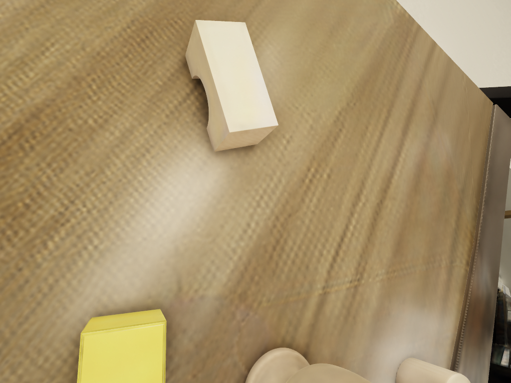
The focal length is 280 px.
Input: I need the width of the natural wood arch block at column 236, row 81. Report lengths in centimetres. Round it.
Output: It's about 3 centimetres across.
